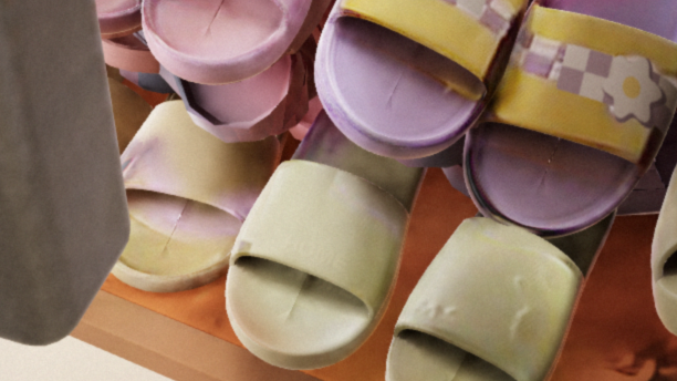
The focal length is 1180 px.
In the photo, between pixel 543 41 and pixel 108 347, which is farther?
pixel 108 347

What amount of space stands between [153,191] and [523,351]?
302 mm

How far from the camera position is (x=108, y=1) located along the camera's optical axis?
0.72 meters

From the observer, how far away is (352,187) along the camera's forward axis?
711mm

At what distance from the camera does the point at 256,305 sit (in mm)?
697

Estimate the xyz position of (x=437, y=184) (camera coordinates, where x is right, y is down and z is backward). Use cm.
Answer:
(7.0, -0.4, -83.9)

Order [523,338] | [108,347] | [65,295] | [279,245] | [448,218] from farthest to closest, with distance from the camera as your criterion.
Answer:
[448,218], [108,347], [279,245], [523,338], [65,295]

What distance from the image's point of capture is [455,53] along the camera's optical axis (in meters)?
0.66

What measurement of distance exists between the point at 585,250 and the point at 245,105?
0.762ft

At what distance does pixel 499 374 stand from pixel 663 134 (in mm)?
165

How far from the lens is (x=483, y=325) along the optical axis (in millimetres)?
653

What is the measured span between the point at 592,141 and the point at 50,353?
1.17 metres

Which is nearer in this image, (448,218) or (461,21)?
(461,21)

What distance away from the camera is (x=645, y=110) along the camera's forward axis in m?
0.66

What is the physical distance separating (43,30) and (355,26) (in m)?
0.27

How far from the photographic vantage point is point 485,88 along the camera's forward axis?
0.68 metres

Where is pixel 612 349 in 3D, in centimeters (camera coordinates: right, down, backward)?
(17.2, 10.0, -74.2)

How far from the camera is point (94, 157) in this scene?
0.53m

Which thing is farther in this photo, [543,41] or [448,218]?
[448,218]

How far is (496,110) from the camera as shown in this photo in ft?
2.22

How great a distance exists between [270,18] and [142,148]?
0.510ft

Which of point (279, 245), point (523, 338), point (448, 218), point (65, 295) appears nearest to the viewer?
point (65, 295)

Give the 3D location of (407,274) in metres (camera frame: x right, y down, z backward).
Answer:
(0.046, 0.055, -0.781)
